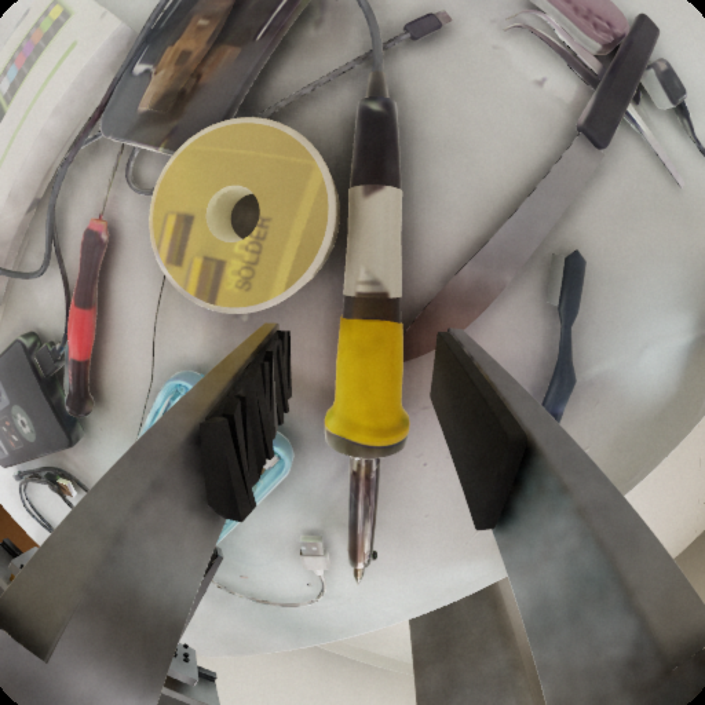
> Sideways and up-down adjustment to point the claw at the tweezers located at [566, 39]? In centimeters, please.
Right by 8.5 cm, then up by 12.9 cm
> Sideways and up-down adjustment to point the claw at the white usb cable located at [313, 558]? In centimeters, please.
Left by 2.5 cm, then down by 13.0 cm
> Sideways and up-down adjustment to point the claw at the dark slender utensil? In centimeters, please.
Right by 7.8 cm, then up by 2.6 cm
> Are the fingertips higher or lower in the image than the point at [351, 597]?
Higher
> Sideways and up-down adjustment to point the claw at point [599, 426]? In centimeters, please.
Right by 12.6 cm, then down by 5.2 cm
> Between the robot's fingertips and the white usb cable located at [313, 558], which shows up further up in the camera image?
The robot's fingertips
